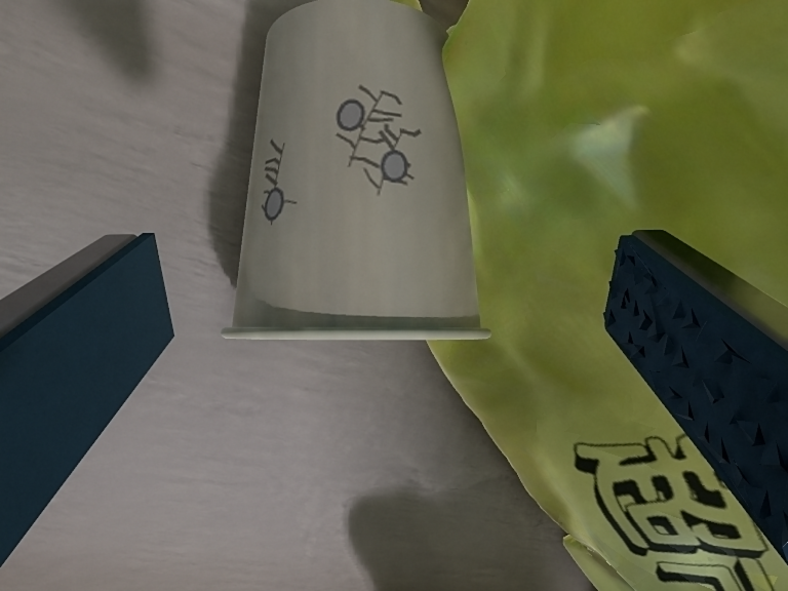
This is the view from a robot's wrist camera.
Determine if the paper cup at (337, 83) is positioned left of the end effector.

Yes

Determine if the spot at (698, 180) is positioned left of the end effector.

No

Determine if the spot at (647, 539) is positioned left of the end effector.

No

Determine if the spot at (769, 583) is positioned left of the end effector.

No

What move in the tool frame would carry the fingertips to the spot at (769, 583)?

11.4 cm to the right, 10.7 cm down, 2.2 cm forward

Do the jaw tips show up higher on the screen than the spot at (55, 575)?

Yes

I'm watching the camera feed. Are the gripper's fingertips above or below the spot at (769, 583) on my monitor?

Above

